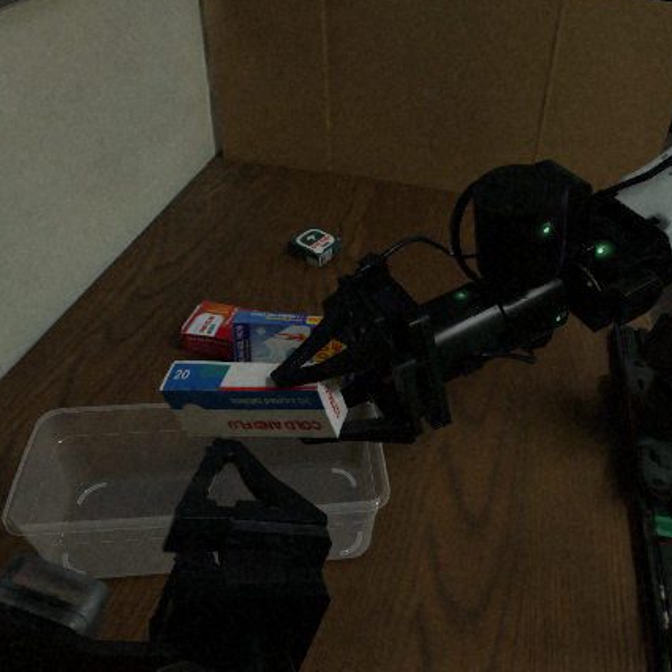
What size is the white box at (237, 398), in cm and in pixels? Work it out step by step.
True span: about 12.3 cm
Edges: (164, 397), (342, 400)
Span in the image = sqrt((342 - 164)^2 + (400 - 397)^2) = 178 px
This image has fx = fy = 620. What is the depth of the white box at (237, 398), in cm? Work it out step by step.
Depth = focal length * true span / span in the image = 620 * 12.3 / 178 = 42.8 cm
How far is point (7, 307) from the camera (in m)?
0.742
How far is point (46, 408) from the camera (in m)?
0.722
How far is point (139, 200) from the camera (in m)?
0.996
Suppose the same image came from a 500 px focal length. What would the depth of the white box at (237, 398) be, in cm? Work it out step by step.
Depth = focal length * true span / span in the image = 500 * 12.3 / 178 = 34.6 cm
